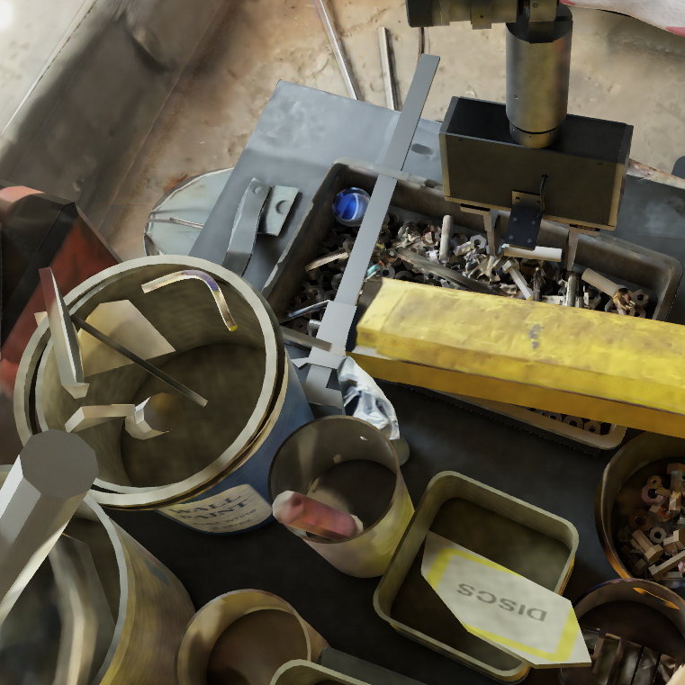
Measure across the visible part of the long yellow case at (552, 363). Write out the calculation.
True span ≈ 8.9 cm
Edge pixels: (543, 409), (564, 305)
Span in the image = sqrt((564 - 543)^2 + (409 - 305)^2) = 106 px
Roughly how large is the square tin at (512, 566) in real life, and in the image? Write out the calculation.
True span ≈ 13.6 cm
Edge pixels: (465, 665), (541, 508)
Span in the image = sqrt((541 - 465)^2 + (665 - 508)^2) = 174 px
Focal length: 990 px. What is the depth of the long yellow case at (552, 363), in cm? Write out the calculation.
Distance = focal length * true span / span in the image = 990 * 8.9 / 106 = 83.1 cm
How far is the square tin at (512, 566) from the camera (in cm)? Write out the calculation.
Distance = focal length * true span / span in the image = 990 * 13.6 / 174 = 77.4 cm
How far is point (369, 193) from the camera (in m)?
1.01
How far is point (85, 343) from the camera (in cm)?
80.0
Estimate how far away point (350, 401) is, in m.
0.81
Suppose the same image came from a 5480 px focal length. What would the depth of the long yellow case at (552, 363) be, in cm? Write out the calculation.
Distance = focal length * true span / span in the image = 5480 * 8.9 / 106 = 460.1 cm
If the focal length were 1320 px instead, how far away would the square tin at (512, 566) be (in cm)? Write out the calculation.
Distance = focal length * true span / span in the image = 1320 * 13.6 / 174 = 103.2 cm
